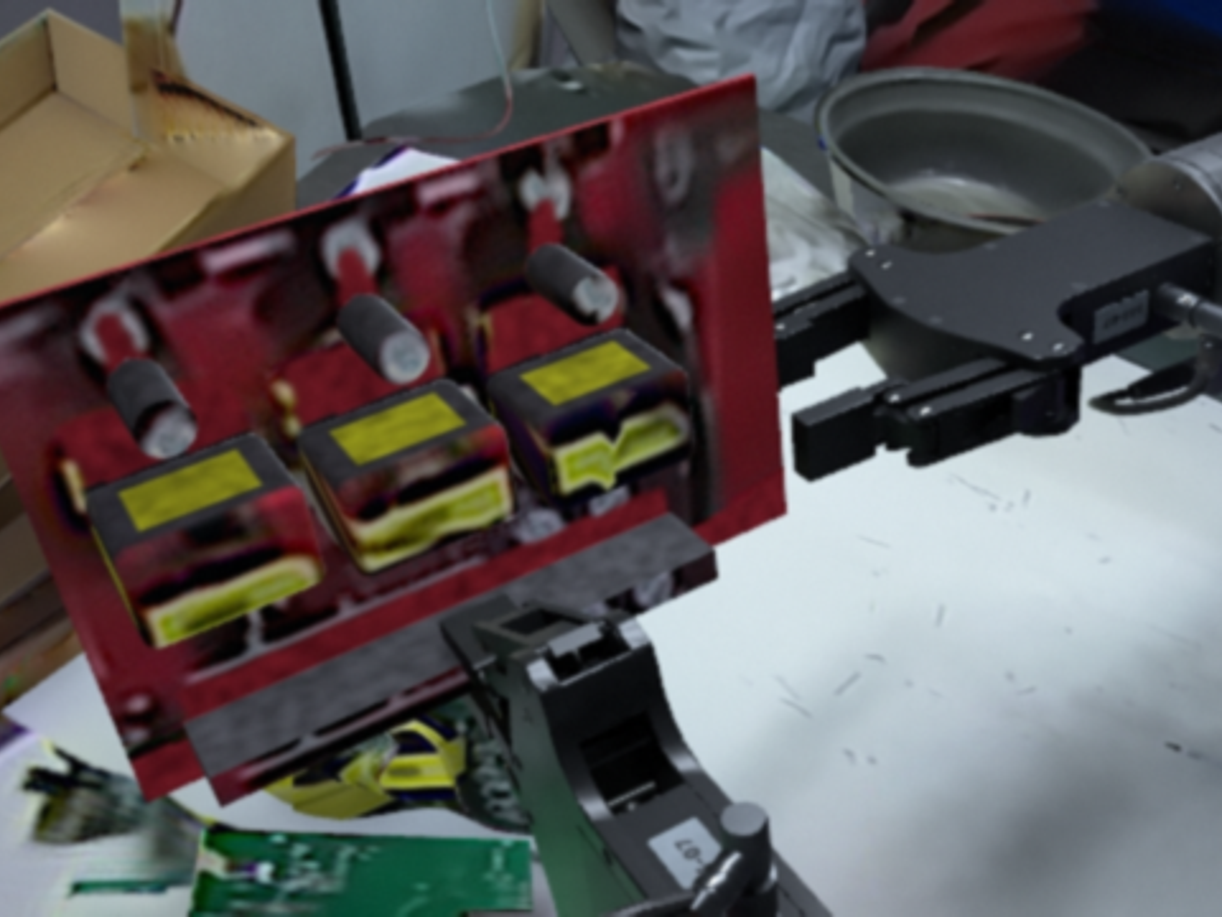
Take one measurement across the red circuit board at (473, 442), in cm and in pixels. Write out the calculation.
Physical span ≈ 17.9 cm
Edge pixels: (51, 572), (776, 350)
Apparent span = √((776 − 51)² + (572 − 350)²) = 758 px
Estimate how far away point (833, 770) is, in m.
0.521
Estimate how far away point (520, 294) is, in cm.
32.7
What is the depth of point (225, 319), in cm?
29.4
